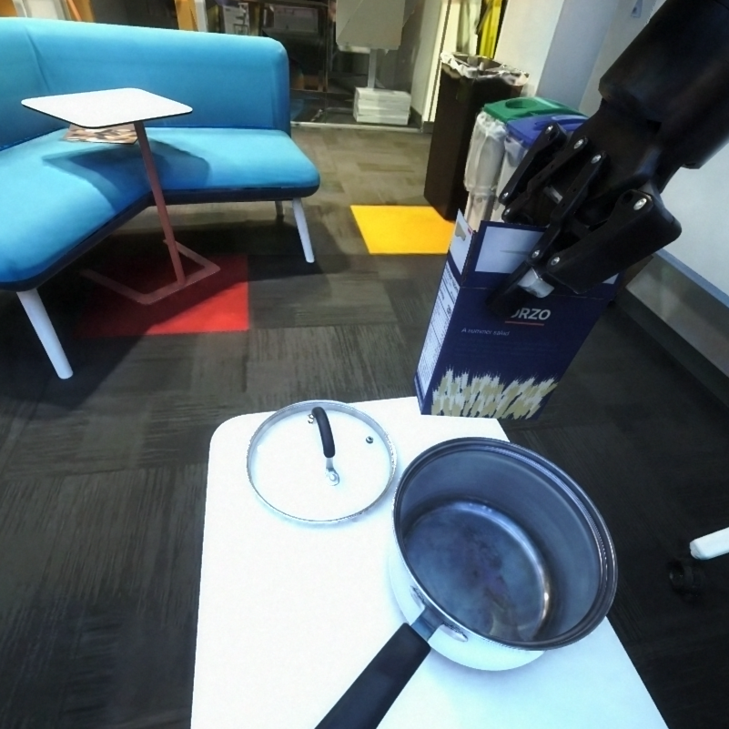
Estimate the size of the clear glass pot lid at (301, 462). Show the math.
Actual size ≈ 16.5 cm
Edge pixels: (245, 462), (395, 462)
Size in the image = 395 - 245 = 150 px
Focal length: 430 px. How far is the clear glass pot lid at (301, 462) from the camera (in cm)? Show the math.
Depth = focal length * actual size / size in the image = 430 * 16.5 / 150 = 47.3 cm
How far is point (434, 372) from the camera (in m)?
0.338
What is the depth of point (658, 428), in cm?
147.7
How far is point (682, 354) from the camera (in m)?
1.760
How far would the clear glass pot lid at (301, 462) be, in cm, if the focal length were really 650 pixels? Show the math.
Depth = focal length * actual size / size in the image = 650 * 16.5 / 150 = 71.5 cm
